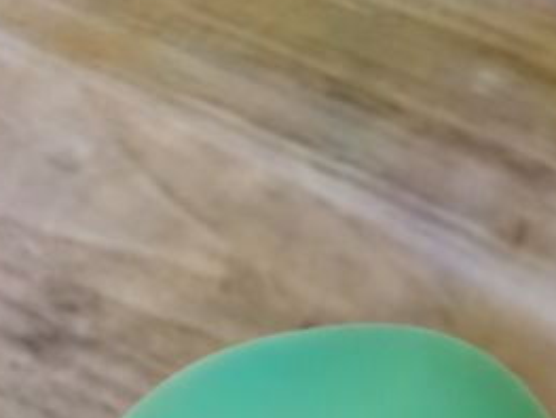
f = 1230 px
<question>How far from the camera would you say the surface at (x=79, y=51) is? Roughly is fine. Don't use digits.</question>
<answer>Twenty-five centimetres.</answer>
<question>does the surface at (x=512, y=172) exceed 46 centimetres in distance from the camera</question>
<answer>No.</answer>
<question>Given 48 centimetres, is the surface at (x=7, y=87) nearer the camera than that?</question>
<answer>Yes.</answer>
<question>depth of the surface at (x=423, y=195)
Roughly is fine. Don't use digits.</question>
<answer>Twenty-three centimetres.</answer>
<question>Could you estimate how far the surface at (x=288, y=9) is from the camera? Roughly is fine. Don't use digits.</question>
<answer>Twenty-six centimetres.</answer>
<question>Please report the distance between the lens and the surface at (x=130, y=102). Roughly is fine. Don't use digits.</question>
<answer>Twenty-five centimetres.</answer>
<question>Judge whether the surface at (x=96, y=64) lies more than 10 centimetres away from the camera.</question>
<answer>Yes.</answer>
